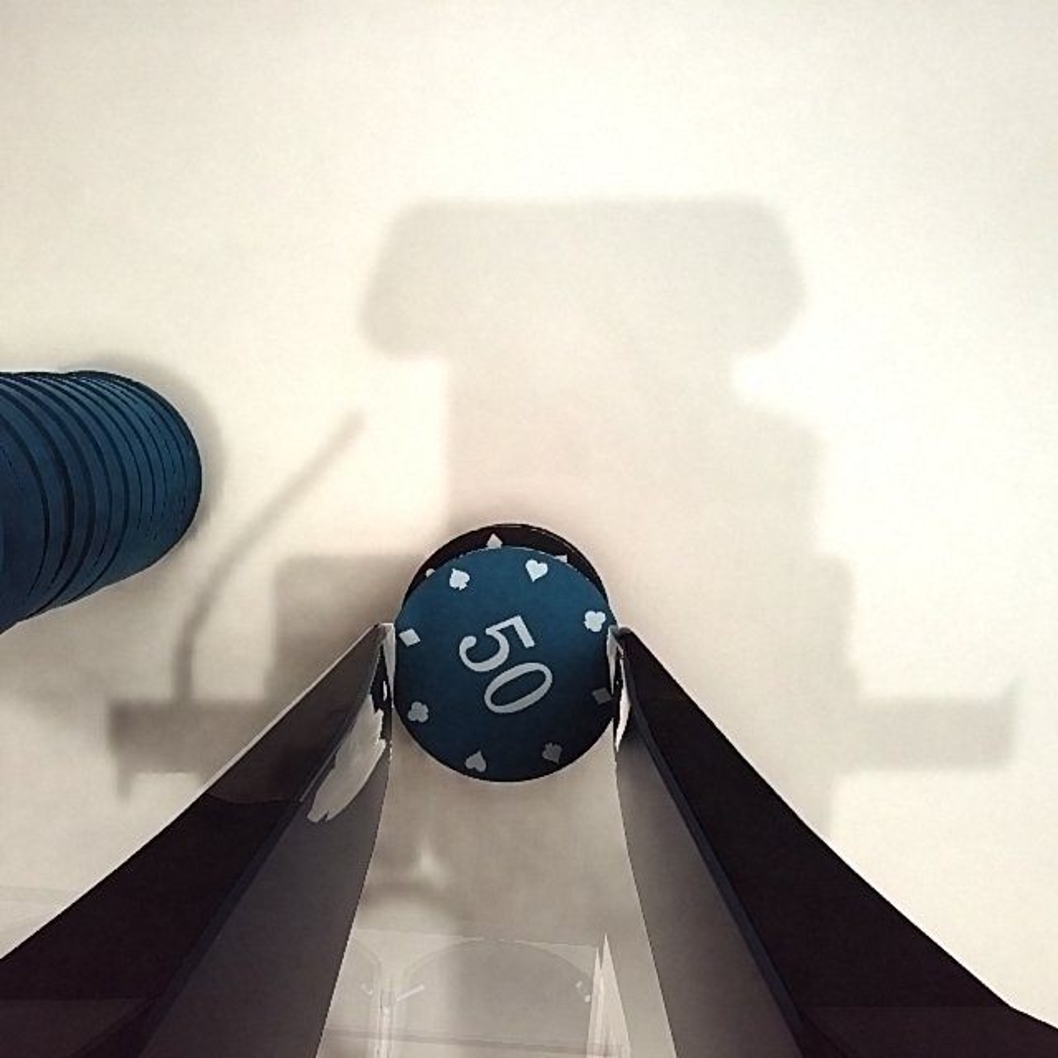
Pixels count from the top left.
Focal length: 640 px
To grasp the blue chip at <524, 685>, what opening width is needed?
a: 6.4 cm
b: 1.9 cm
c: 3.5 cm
c
